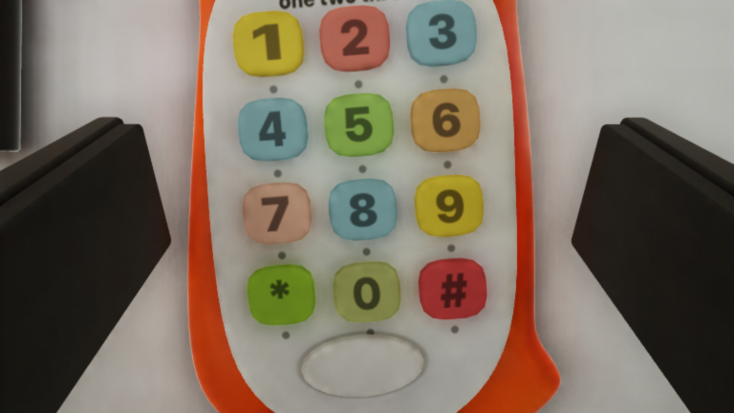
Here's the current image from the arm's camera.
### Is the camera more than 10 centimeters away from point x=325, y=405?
No

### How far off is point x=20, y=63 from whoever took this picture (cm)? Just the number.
9.8

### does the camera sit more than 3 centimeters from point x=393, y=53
Yes

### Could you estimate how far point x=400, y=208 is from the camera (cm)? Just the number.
7.9

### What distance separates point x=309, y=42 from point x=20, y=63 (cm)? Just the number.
6.9

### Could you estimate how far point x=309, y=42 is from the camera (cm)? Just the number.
7.8

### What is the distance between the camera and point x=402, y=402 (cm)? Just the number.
8.2

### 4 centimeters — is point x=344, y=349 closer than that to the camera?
No

